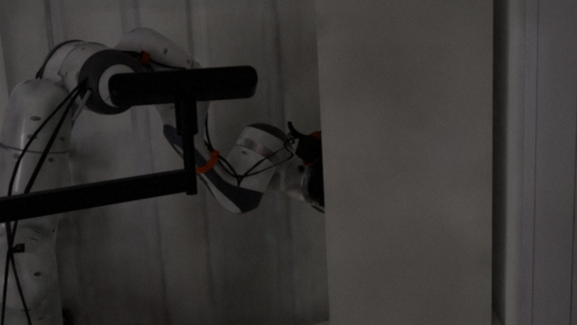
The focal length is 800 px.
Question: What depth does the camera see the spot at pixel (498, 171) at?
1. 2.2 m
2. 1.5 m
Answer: 2

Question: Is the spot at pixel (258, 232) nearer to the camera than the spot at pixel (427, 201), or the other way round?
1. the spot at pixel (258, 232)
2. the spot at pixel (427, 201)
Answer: 2

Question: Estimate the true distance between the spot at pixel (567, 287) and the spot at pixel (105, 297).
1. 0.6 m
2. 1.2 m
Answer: 2

